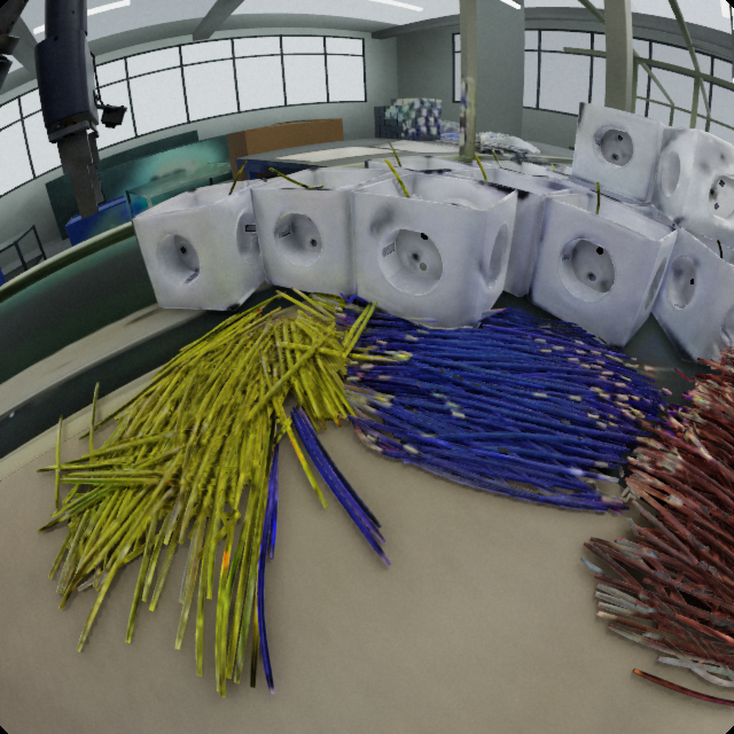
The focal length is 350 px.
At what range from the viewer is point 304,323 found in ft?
0.63

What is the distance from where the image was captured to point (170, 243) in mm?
213

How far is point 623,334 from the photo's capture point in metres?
0.17

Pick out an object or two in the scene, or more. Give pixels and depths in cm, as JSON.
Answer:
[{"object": "piled yellow wires", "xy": [176, 490], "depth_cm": 11.7}, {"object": "piled brown wires", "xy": [685, 564], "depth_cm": 7.3}, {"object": "white socket housing", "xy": [189, 251], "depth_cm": 22.0}, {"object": "piled blue wires", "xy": [435, 459], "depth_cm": 13.0}]

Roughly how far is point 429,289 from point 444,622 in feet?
0.51

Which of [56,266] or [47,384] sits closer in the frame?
[47,384]

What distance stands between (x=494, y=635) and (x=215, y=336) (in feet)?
0.65

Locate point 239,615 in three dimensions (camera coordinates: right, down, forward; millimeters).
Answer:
(-39, 76, 85)

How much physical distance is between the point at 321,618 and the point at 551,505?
90mm

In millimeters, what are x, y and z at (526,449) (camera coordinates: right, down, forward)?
(64, 33, 129)

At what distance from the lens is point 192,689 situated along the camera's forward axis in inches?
2.59

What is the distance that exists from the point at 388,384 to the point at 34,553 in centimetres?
18.6

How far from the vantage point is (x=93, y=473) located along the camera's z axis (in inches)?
4.62

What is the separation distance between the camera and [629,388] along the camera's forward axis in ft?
0.46

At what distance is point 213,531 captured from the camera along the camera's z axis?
10.8 cm

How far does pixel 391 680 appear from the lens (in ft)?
0.24

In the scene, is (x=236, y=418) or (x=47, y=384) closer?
(x=236, y=418)

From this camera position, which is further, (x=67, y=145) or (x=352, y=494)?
(x=67, y=145)
